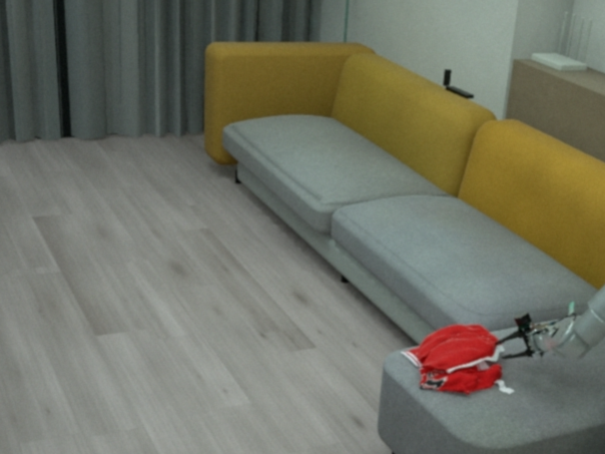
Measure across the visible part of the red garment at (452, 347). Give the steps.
Actual size ≈ 23.7 cm
Edge pixels: (415, 357), (496, 337)
Size in pixels = √((496 − 415)² + (357 − 337)²) = 83 px
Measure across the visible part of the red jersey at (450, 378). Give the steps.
Actual size ≈ 22.0 cm
Edge pixels: (420, 379), (501, 377)
Size in pixels = √((501 − 420)² + (379 − 377)²) = 81 px
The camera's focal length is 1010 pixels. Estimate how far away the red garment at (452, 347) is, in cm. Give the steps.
Distance = focal length × actual size / size in pixels = 1010 × 23.7 / 83 = 288.4 cm
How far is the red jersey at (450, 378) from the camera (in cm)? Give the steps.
Distance = focal length × actual size / size in pixels = 1010 × 22.0 / 81 = 274.3 cm
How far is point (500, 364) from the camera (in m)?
2.83
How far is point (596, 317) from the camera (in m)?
2.41
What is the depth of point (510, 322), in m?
3.24
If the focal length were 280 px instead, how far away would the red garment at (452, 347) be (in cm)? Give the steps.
Distance = focal length × actual size / size in pixels = 280 × 23.7 / 83 = 80.0 cm
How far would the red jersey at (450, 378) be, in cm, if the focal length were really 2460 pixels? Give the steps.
Distance = focal length × actual size / size in pixels = 2460 × 22.0 / 81 = 668.1 cm
